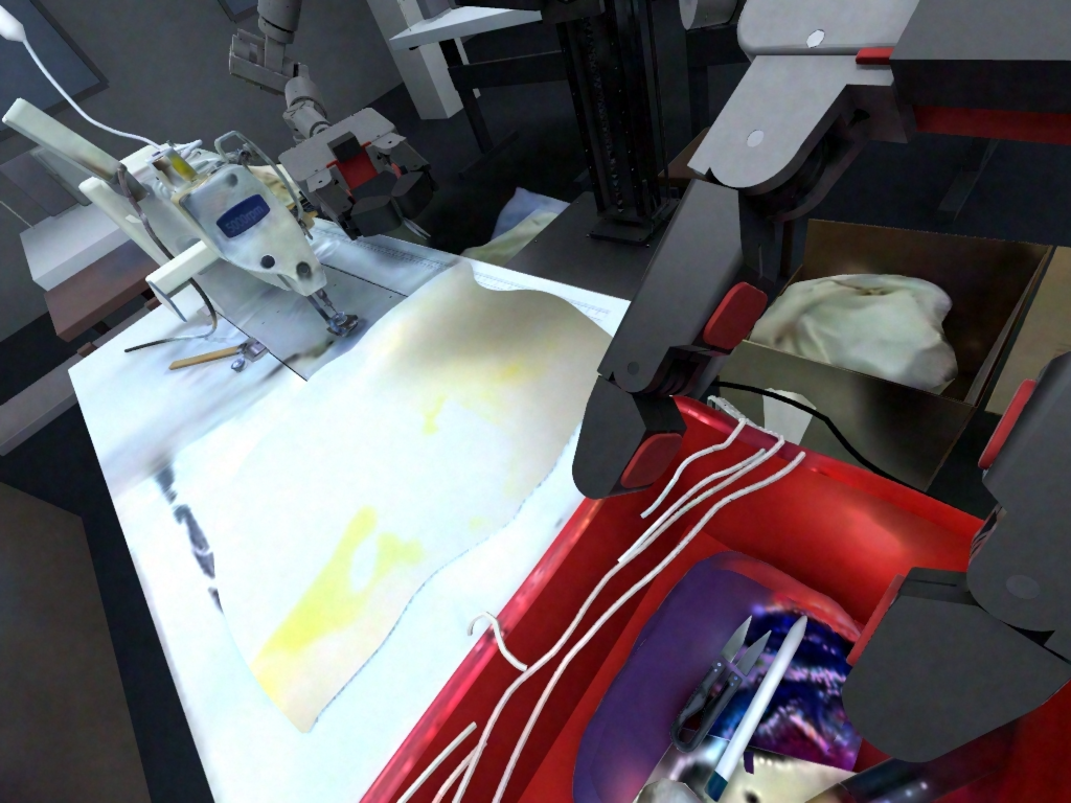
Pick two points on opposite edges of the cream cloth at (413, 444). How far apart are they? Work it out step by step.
True span: about 44.9 cm
Opposite edges: (232, 635), (556, 295)
Span in pixels = sqrt((556 - 232)^2 + (635 - 295)^2) = 470 px
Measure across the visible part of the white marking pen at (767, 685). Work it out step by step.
True span: about 13.8 cm
Opposite edges: (710, 797), (803, 616)
Span in pixels = sqrt((803 - 710)^2 + (797 - 616)^2) = 203 px
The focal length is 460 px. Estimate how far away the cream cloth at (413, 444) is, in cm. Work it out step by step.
Distance = focal length * true span / span in pixels = 460 * 44.9 / 470 = 43.9 cm
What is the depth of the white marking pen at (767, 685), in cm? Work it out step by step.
Distance = focal length * true span / span in pixels = 460 * 13.8 / 203 = 31.3 cm
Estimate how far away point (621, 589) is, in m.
0.401
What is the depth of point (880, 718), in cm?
13.9
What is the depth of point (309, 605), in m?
0.372
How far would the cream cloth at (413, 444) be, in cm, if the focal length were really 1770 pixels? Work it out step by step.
Distance = focal length * true span / span in pixels = 1770 * 44.9 / 470 = 169.1 cm
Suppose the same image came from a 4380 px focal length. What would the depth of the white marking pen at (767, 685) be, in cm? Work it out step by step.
Distance = focal length * true span / span in pixels = 4380 * 13.8 / 203 = 297.8 cm
